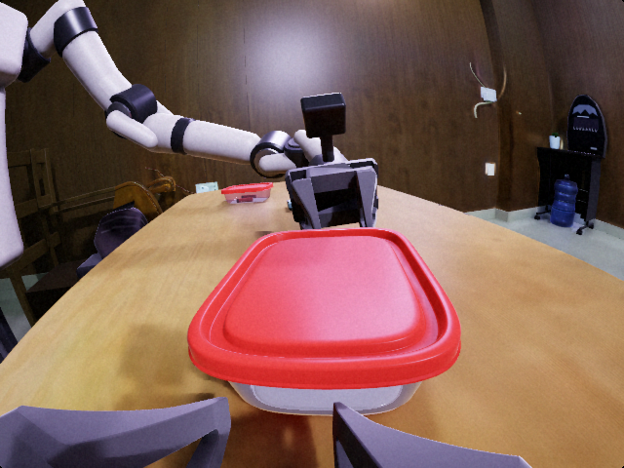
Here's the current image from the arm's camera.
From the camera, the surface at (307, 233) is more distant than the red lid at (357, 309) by 4.1 in.
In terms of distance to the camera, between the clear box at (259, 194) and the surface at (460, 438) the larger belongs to the clear box at (259, 194).
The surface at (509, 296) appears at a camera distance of 7.0 in.
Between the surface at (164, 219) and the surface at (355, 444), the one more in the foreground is the surface at (355, 444).
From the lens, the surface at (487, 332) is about 5.7 in away.
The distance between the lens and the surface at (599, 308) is 5.0 in.
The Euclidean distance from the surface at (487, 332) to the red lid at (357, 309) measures 4.3 in.
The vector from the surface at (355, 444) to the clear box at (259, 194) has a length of 24.2 in.
